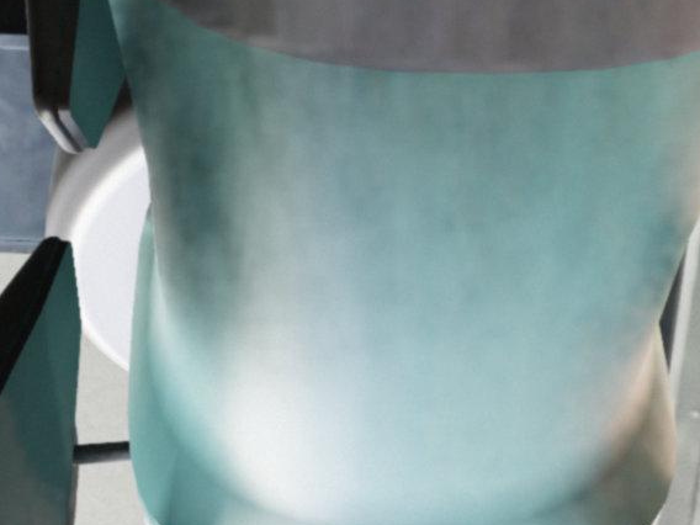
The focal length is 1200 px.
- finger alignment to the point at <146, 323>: 3.1 centimetres left and 1.3 centimetres down
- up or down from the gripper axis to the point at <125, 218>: Down
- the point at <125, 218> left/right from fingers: 4.2 centimetres left
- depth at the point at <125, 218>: 19.3 centimetres
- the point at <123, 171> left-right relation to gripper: Left
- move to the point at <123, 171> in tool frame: 4.0 centimetres left, 1.4 centimetres down and 5.4 centimetres forward
